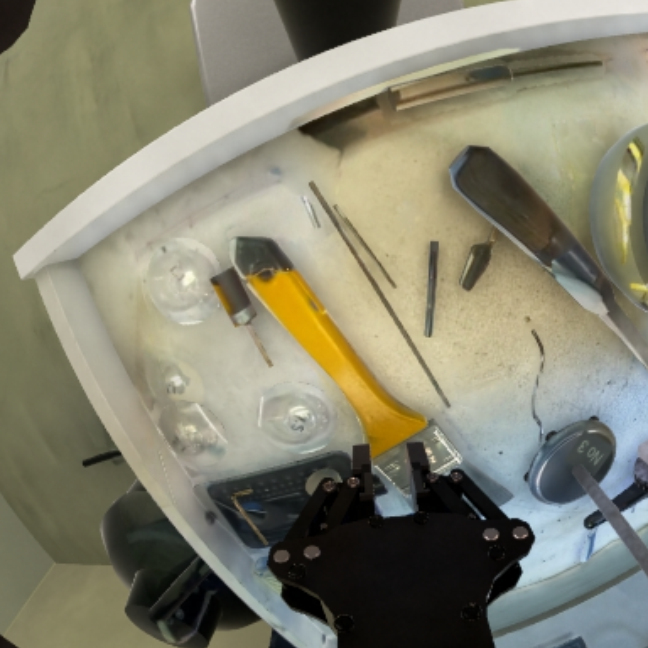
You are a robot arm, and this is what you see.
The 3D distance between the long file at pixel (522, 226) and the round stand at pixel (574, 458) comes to sixteen centimetres.
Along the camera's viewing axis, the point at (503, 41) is thirteen centimetres out.
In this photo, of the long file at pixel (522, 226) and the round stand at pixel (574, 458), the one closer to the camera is the long file.
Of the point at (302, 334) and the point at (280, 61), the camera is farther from the point at (280, 61).
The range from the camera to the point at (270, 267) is nineteen centimetres.
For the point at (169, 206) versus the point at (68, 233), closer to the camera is the point at (68, 233).
